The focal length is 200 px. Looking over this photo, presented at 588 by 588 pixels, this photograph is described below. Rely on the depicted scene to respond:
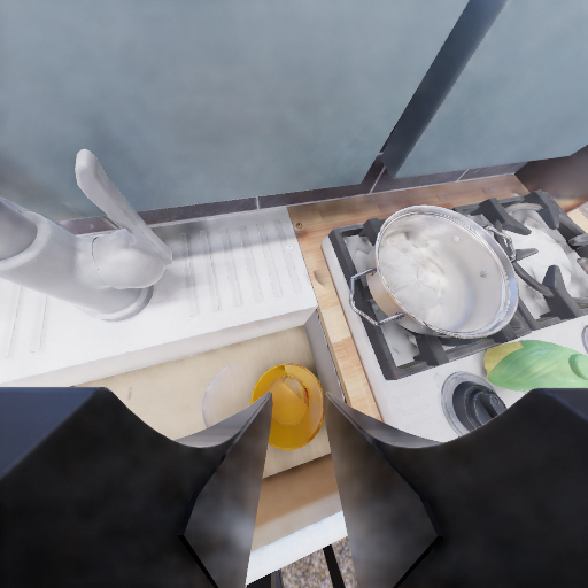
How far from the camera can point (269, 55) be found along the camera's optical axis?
81 millimetres

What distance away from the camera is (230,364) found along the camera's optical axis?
0.240 meters

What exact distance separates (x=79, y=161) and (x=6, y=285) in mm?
176

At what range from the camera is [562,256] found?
0.670 ft

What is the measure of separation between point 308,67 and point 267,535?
0.275 metres

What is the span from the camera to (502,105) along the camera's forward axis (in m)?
0.132

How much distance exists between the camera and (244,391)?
23.1 centimetres

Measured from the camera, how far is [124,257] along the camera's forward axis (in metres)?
0.114

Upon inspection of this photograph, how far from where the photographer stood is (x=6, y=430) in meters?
0.014

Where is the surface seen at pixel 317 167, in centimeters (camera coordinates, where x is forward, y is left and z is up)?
(14.1, -1.7, 9.1)

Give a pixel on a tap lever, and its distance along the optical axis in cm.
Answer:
[139, 258], 11.8 cm

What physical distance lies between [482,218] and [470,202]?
39mm

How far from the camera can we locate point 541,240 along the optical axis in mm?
209

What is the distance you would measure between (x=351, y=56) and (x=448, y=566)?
0.158 metres

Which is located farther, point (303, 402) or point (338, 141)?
point (303, 402)

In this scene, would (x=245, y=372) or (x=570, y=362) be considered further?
(x=245, y=372)

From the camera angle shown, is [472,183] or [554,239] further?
[472,183]

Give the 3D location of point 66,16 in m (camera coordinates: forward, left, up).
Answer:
(0.061, 0.070, 0.086)
